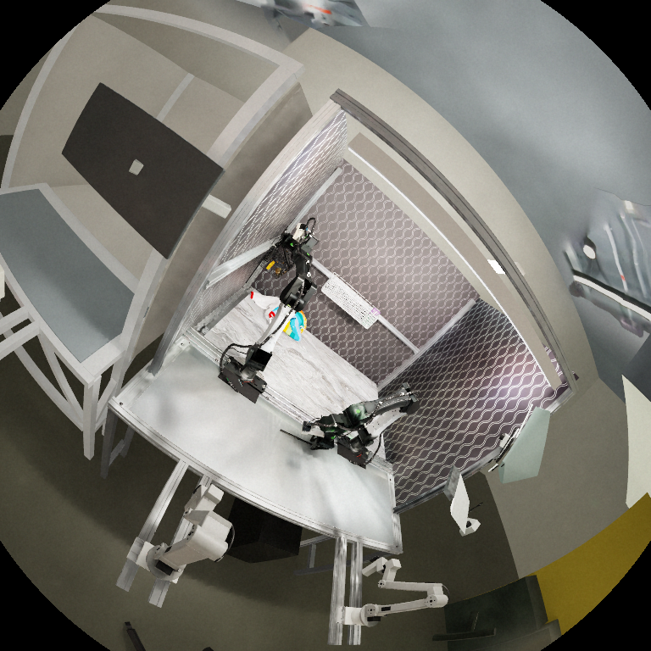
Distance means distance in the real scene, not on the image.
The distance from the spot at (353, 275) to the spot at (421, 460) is 115 centimetres.
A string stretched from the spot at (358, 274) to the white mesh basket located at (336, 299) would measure 22 centimetres.
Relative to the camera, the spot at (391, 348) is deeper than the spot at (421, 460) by 72 centimetres.
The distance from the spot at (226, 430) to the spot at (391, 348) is 132 centimetres.
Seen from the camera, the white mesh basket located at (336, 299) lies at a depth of 164 centimetres.
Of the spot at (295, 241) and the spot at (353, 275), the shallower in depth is the spot at (295, 241).
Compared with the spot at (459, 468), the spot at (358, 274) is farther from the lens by 75 centimetres.
